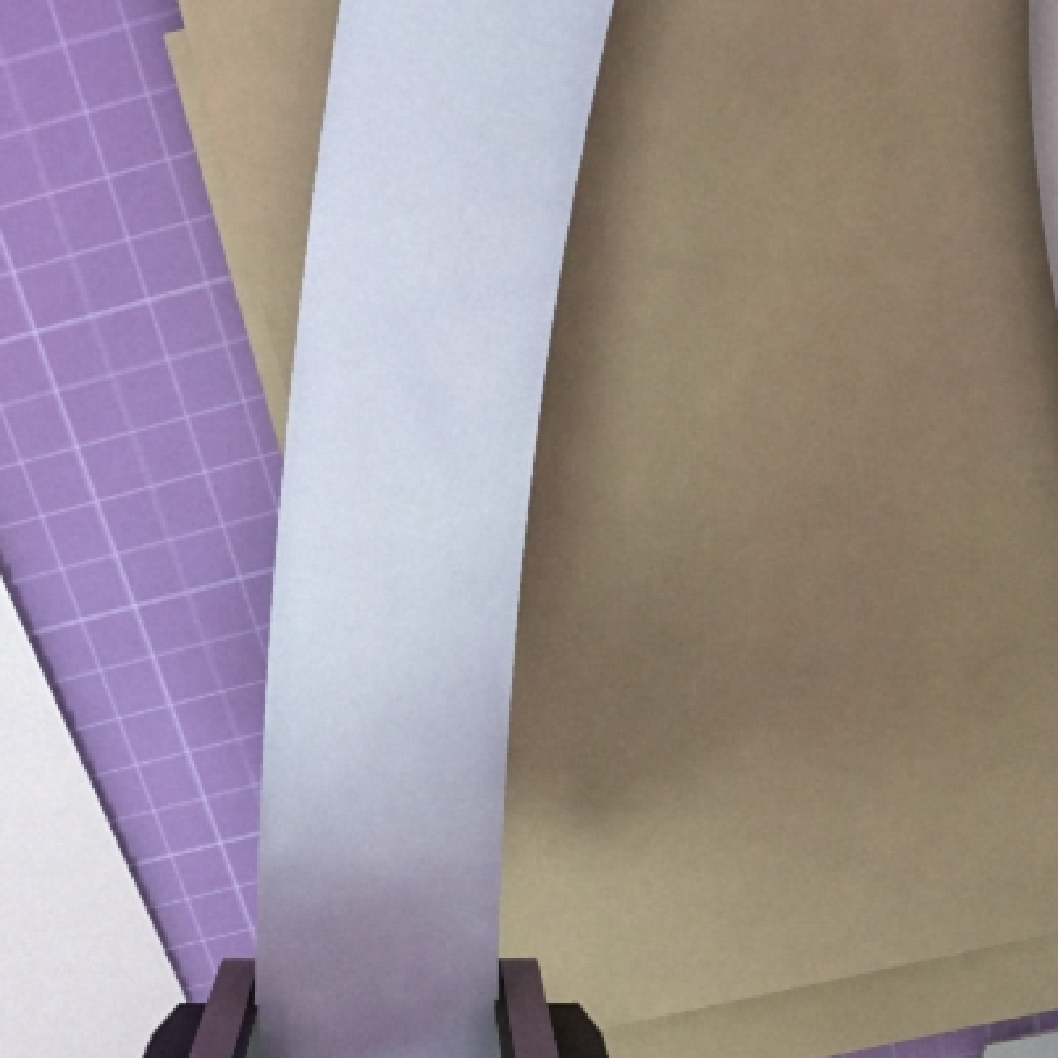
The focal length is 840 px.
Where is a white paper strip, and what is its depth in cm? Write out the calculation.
Position in the image: (405, 794)
Opposite edges: (294, 370), (540, 406)
Apparent size = sqrt((540 - 294)^2 + (406 - 370)^2) = 249 px
Physical size ≈ 3.1 cm
Distance from the camera = focal length * physical size / apparent size = 840 * 3.1 / 249 = 10.5 cm
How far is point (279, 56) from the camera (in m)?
0.127
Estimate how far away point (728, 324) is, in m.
0.137
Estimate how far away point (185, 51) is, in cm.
12.8
